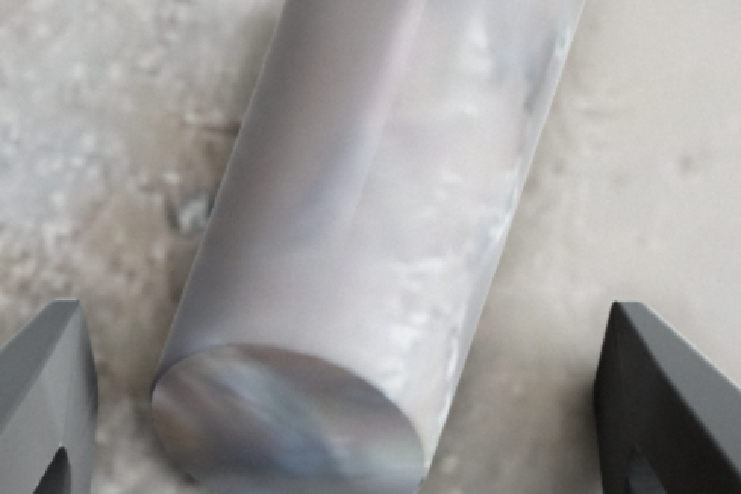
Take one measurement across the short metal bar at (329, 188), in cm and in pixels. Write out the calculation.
Real size ≈ 2.7 cm
Edge pixels: (230, 156), (502, 246)
Size in the image = sqrt((502 - 230)^2 + (246 - 156)^2) = 287 px
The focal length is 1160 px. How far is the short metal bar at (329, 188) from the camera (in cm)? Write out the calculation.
Distance = focal length * real size / size in the image = 1160 * 2.7 / 287 = 10.9 cm
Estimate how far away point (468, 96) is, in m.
0.103
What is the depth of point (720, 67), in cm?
12.6
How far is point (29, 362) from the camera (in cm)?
10.0
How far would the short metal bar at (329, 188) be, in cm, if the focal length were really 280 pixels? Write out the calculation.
Distance = focal length * real size / size in the image = 280 * 2.7 / 287 = 2.6 cm
